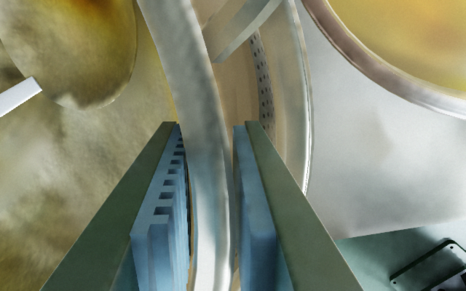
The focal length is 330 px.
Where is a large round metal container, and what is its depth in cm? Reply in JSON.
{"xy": [300, 37], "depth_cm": 8.4}
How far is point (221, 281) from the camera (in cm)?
6.2
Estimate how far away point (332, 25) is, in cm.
11.5
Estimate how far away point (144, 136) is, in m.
0.136
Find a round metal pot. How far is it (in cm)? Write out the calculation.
Position in the image: (423, 100)
Edges: (307, 12), (455, 118)
Size in the image = √((455 − 307)² + (118 − 12)²) = 182 px
Actual size ≈ 6.4 cm
Distance = focal length × actual size ÷ size in the image = 330 × 6.4 ÷ 182 = 11.6 cm
